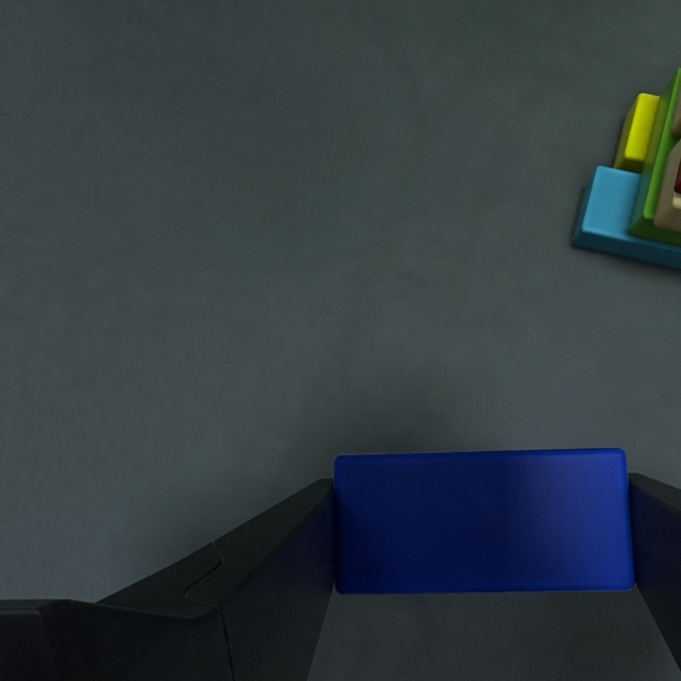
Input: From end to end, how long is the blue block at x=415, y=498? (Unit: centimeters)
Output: Probably 5.5 cm.
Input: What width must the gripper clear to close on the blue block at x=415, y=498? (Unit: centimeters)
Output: Around 2.6 cm, I'd say.
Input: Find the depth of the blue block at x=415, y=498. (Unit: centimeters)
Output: It's about 9.9 cm away.
